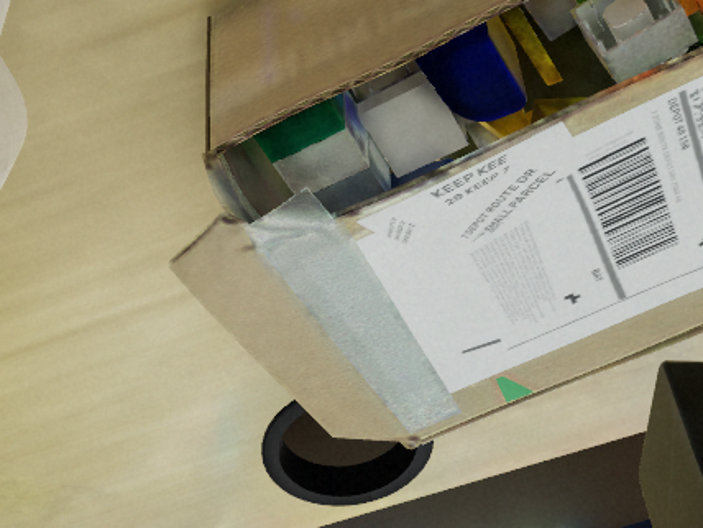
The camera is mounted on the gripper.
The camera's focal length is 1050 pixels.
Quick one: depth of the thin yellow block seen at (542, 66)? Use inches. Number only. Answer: 15.4
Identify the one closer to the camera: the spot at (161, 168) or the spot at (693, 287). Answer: spot at (693, 287)
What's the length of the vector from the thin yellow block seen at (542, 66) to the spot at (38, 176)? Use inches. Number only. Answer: 8.8
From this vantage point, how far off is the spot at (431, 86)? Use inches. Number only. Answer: 15.2
